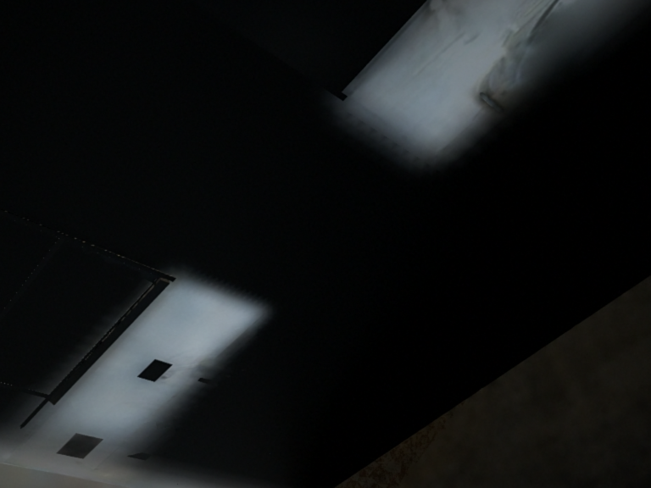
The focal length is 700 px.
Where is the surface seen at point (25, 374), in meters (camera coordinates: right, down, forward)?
(-0.991, 0.433, 2.300)

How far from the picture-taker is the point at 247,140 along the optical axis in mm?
1770

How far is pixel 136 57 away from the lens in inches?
61.26

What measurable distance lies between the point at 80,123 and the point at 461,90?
94.3 centimetres

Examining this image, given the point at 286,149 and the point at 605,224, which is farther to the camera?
the point at 605,224

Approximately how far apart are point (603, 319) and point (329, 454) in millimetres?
1291

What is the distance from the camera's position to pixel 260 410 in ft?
8.855

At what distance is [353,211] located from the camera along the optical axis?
201.3 cm

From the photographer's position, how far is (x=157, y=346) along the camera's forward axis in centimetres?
230.7

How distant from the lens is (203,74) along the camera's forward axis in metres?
1.614

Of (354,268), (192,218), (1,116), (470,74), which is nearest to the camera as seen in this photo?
(1,116)

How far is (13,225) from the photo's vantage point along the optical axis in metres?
1.842

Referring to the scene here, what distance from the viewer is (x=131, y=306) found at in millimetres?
2144

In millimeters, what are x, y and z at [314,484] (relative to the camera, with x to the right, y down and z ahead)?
(-53, 1118, 3234)

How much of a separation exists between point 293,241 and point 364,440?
131.3 centimetres

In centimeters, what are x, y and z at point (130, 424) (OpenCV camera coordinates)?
(-73.5, 67.7, 261.4)

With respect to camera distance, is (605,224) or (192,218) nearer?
(192,218)

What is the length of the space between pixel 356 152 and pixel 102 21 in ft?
2.336

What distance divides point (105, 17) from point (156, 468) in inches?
78.95

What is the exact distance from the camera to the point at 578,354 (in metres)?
2.586

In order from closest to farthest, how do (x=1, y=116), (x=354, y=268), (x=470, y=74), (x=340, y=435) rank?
(x=1, y=116)
(x=470, y=74)
(x=354, y=268)
(x=340, y=435)

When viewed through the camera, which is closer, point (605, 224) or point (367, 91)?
point (367, 91)

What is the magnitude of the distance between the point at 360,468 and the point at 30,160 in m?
2.130
